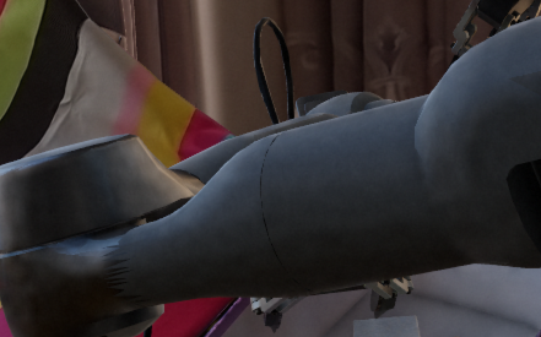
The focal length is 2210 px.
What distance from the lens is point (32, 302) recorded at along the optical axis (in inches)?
47.74

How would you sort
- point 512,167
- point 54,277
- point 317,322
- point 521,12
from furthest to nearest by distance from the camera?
point 317,322 > point 521,12 > point 54,277 > point 512,167

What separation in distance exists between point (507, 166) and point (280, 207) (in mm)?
138

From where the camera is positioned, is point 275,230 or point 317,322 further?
point 317,322

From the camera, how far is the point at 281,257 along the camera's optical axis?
113.1cm

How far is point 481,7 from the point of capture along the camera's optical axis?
179.7 cm

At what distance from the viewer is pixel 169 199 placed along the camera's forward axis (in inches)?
49.91

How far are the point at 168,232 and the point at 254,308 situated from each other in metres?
0.595

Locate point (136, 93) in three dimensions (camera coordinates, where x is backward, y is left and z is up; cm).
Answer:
(-205.6, 12.5, 7.0)

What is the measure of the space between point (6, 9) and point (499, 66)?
110.3cm

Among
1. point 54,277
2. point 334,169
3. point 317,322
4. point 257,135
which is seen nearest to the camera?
point 334,169

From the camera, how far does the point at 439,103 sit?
1062mm

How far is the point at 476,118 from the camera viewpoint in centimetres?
103.8

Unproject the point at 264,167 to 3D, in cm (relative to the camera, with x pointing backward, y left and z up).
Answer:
(-113.6, 0.3, 0.1)

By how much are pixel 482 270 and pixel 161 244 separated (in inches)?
34.52

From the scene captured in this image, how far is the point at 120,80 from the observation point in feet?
6.739

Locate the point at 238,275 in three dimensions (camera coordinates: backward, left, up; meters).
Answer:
(-1.149, 0.017, -0.056)

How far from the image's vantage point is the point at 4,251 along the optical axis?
1220 millimetres

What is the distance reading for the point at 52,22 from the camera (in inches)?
81.11

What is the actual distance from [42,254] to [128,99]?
2.814 ft

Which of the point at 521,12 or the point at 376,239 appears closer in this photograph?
the point at 376,239

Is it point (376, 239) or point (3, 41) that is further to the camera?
point (3, 41)

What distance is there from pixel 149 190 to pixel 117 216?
0.036m
